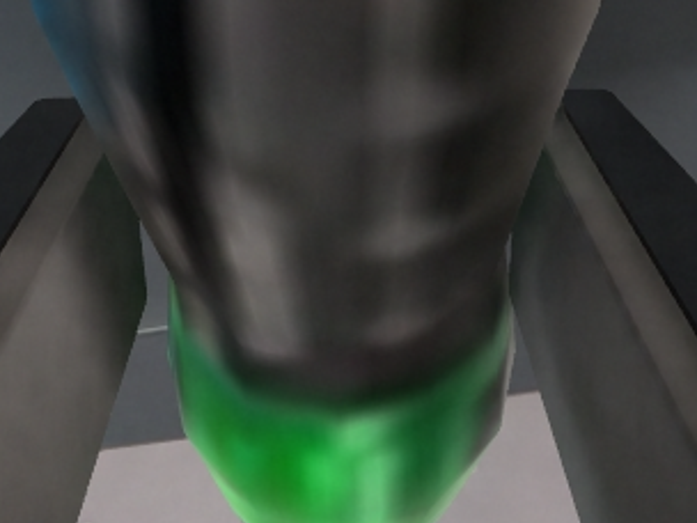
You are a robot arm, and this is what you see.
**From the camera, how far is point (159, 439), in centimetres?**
18.7

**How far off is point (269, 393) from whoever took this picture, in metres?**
0.082

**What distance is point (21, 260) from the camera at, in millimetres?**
61

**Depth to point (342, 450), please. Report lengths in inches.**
3.3

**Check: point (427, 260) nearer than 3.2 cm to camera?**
no

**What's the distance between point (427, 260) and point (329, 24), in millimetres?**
23

